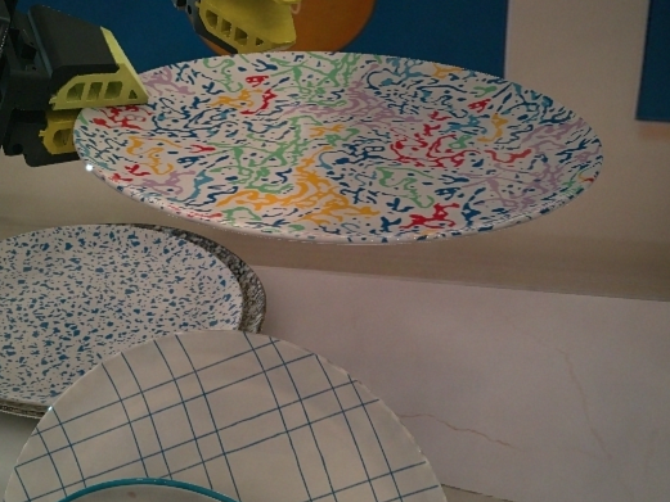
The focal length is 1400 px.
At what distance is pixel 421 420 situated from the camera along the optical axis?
3.369 feet

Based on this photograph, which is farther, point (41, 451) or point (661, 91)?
point (661, 91)

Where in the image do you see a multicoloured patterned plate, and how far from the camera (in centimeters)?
(239, 155), 66.9 centimeters

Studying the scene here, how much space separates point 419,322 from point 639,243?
220mm

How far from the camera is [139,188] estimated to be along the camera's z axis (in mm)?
620

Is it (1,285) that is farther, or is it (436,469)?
(1,285)

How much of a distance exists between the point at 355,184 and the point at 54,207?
2.260 feet

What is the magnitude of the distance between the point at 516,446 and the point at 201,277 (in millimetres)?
311

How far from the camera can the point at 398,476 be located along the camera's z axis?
67.8 cm

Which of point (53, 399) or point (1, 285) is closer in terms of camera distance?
point (53, 399)

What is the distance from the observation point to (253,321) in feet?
3.605

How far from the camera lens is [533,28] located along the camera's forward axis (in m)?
1.131

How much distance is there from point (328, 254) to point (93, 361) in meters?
0.283

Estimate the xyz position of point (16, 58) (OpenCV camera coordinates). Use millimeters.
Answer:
(-151, -91, 661)

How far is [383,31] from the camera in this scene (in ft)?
3.771

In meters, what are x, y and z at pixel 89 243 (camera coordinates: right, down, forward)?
(-0.212, -0.007, 1.203)

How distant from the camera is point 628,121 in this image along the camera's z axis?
1.161 meters

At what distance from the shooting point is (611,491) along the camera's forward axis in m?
0.962
